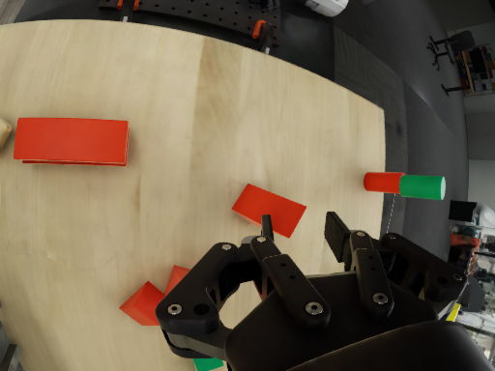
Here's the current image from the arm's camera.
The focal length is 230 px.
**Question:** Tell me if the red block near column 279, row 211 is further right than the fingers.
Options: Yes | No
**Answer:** No

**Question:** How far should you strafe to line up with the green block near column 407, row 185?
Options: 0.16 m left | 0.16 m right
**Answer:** 0.16 m right

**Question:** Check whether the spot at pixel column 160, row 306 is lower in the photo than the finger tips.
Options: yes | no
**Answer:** yes

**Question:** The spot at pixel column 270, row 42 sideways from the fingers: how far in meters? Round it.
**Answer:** 0.01 m left

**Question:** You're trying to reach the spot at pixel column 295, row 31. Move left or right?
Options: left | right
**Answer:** right

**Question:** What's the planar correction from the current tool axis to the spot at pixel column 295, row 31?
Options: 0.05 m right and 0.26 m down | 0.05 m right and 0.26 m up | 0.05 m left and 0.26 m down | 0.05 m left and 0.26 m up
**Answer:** 0.05 m right and 0.26 m up

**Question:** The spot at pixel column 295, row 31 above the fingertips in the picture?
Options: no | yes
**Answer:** yes

